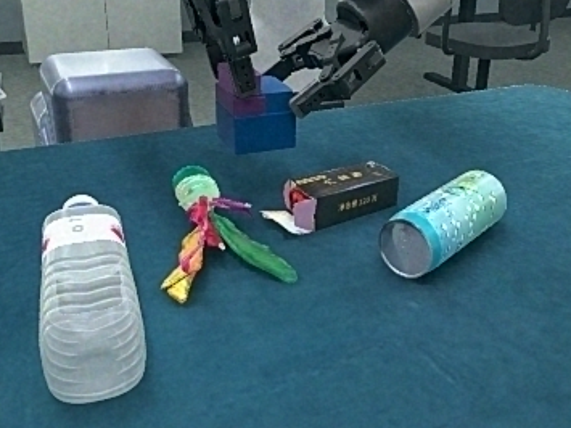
Operator: Calculate the distance from the small black carton at (382, 189) to the surface at (390, 309).
Robot: 17.6 centimeters
Operator: ok so the light blue drink can at (425, 221) and the small black carton at (382, 189), which one is further away from the camera in this shot
Robot: the small black carton
Operator: At what distance from the camera does the colourful feather shuttlecock at (187, 179) appear?
Robot: 67.3 centimeters
Operator: Compared to the purple block at (256, 108), how much farther from the lens is the surface at (0, 155)?
Robot: 16.6 centimeters
Operator: Let me know the depth of the clear plastic bottle at (69, 341).
Robot: 41.4 centimeters
Operator: Is the surface at (499, 272) less than 100 centimeters away from where the picture was taken?
Robot: yes
